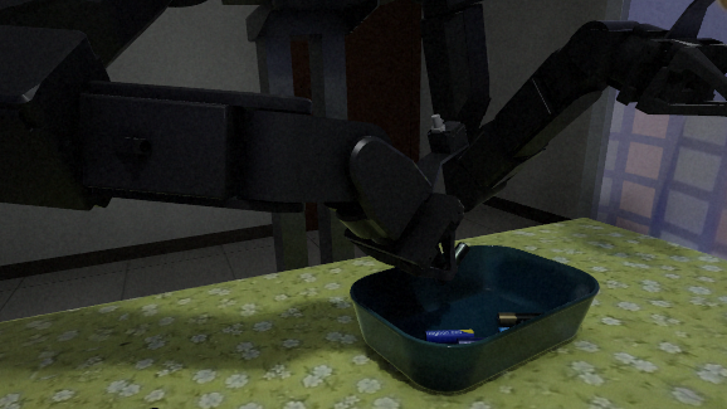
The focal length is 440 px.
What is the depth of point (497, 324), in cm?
49.1
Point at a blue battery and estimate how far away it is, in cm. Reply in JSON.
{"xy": [432, 336], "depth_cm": 45.4}
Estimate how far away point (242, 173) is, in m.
0.296
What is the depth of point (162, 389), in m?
0.418
